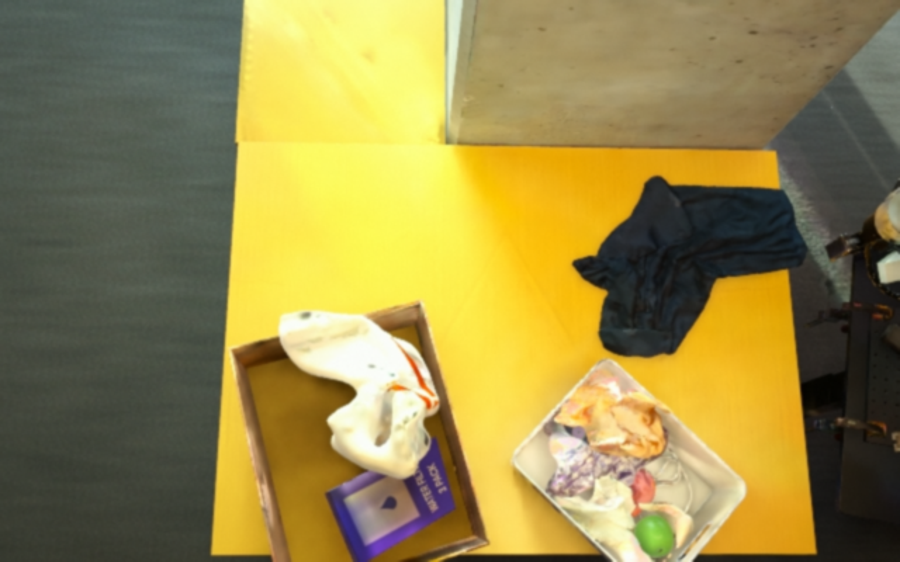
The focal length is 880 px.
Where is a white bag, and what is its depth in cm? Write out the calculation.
Location: (394, 373)
Edges: (332, 313), (413, 474)
Size in pixels = sqrt((413 - 332)^2 + (474 - 313)^2) = 180 px
True size ≈ 32.1 cm
Distance from the camera = focal length * true size / size in pixels = 880 * 32.1 / 180 = 156.9 cm
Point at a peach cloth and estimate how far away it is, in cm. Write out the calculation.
Location: (612, 427)
Edges: (598, 452), (634, 389)
Size in pixels = sqrt((634 - 598)^2 + (452 - 389)^2) = 73 px
True size ≈ 14.8 cm
Distance from the camera = focal length * true size / size in pixels = 880 * 14.8 / 73 = 178.4 cm
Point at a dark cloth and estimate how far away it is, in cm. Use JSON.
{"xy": [703, 240], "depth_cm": 200.7}
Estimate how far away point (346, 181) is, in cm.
201.3
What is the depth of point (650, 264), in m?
1.988
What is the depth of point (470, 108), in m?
1.874
